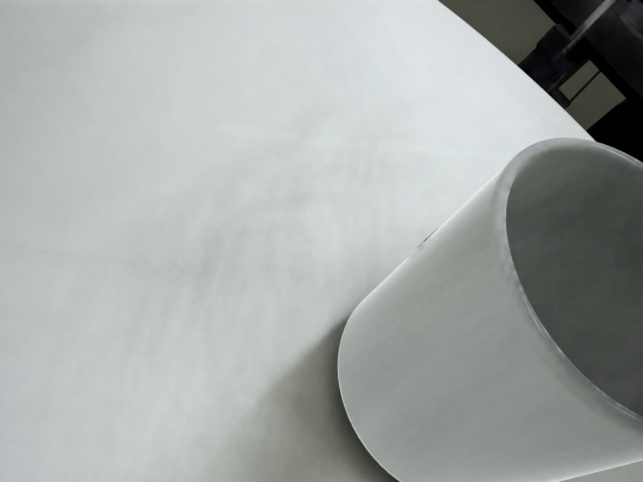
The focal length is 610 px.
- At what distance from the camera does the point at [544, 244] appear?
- 21.1cm.
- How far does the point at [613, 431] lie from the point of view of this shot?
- 13.3cm.
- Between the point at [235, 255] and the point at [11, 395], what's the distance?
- 9.0cm.
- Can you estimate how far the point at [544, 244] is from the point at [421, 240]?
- 7.5cm.
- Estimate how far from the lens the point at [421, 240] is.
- 27.9cm.
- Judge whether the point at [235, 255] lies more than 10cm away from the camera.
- Yes.
